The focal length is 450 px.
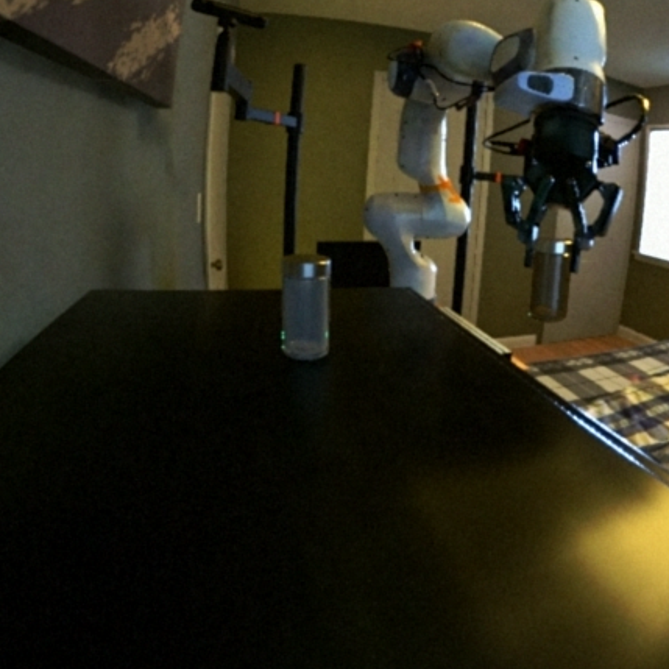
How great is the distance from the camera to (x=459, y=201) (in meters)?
0.983

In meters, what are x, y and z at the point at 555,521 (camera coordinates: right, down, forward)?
(0.109, 0.103, 0.205)

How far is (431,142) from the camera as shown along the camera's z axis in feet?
2.998

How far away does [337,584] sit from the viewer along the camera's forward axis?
0.182m

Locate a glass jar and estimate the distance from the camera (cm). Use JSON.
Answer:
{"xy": [312, 326], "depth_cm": 40.1}

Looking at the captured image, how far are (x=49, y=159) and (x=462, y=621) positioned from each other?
556 mm

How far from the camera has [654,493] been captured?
0.683ft

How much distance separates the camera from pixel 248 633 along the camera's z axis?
0.155m

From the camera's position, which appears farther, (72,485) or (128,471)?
(128,471)

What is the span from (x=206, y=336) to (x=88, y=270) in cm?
27.3

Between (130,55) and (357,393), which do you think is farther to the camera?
(130,55)

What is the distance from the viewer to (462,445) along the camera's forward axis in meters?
0.284

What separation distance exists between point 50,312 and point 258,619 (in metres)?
0.451

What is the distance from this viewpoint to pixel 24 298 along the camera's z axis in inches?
15.93

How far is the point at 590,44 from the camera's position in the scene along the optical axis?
36.8cm

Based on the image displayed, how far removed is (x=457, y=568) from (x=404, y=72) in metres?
0.865

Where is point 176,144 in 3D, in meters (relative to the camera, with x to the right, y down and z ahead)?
(-0.473, -0.513, 1.171)

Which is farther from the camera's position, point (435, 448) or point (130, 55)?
point (130, 55)
